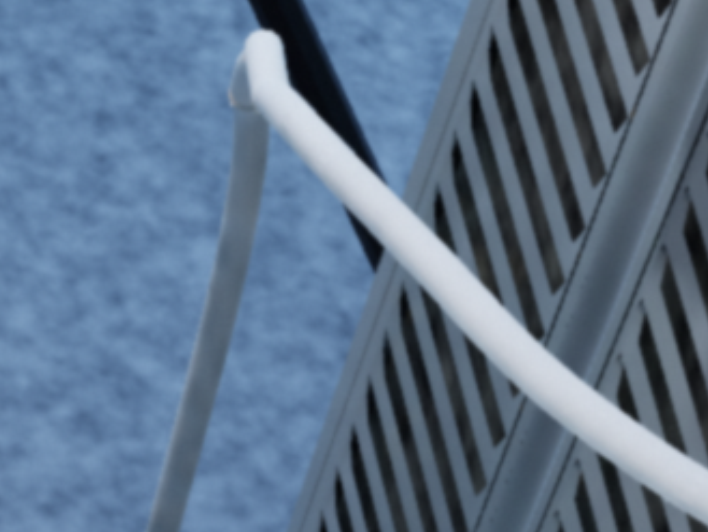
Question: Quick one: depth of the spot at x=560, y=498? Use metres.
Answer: Approximately 1.25 m.

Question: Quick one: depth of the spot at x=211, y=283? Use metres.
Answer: Approximately 1.35 m.

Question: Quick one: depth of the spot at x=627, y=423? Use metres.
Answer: Approximately 0.99 m.

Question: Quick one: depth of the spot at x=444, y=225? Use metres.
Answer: Approximately 1.36 m.

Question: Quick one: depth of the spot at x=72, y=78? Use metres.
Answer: Approximately 2.27 m.

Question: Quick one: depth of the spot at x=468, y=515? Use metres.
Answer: Approximately 1.31 m.

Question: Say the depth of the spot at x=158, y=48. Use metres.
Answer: Approximately 2.29 m.

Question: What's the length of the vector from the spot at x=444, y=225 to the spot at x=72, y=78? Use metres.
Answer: Approximately 0.92 m.

